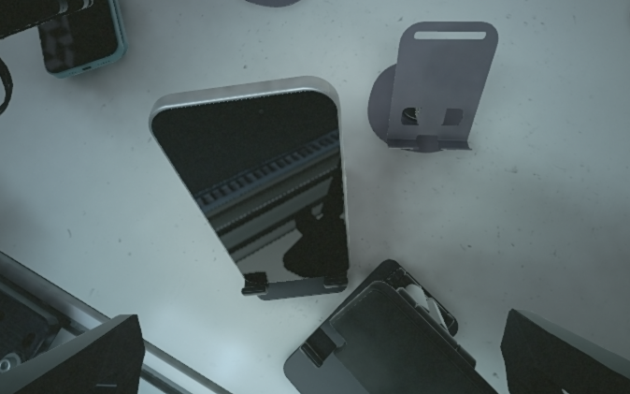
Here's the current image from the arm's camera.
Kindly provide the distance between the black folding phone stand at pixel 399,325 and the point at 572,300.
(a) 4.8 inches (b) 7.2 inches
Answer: (b)
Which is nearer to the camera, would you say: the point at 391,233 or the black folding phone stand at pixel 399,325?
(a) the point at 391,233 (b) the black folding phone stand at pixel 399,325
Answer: (b)
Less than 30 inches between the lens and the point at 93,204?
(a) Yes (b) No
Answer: (a)
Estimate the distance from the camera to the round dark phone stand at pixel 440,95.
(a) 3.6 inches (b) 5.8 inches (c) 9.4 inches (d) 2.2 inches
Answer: (c)
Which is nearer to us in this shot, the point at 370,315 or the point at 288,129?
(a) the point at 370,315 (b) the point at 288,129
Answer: (b)
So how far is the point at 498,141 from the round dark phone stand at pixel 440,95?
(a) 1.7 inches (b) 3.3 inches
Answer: (b)
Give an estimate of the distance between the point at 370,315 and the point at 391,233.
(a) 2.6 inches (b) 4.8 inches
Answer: (b)
